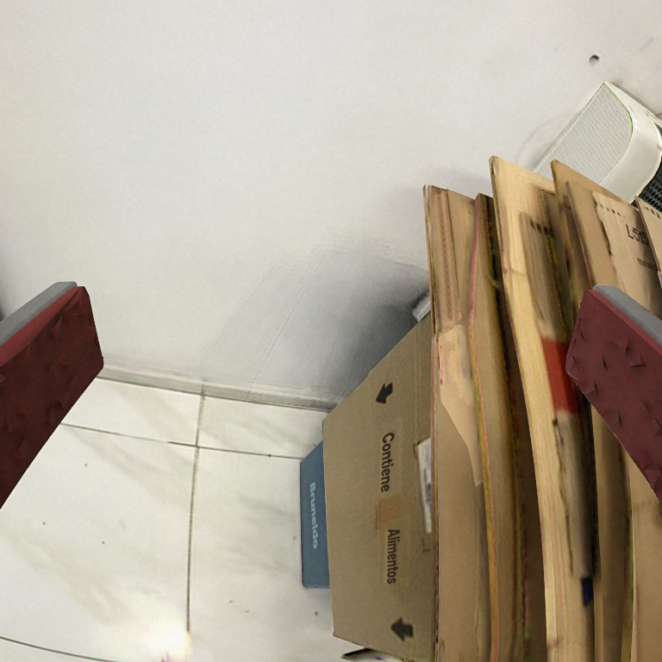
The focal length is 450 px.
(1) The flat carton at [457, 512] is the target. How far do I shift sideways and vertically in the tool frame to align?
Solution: 7.0 centimeters right and 18.6 centimeters down
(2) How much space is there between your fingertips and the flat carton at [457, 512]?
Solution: 22.8 centimeters
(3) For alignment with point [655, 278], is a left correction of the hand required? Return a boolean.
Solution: False
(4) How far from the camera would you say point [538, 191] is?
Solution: 35.5 centimeters
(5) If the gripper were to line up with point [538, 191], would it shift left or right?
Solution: Right
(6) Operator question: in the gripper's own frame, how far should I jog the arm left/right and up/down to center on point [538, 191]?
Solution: 17.0 centimeters right and 2.0 centimeters down
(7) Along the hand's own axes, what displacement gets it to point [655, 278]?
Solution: 23.5 centimeters right, 6.1 centimeters down and 20.0 centimeters forward
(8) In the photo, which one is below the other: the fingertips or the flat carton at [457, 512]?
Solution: The flat carton at [457, 512]
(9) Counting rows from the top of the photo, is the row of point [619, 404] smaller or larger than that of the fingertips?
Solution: Larger
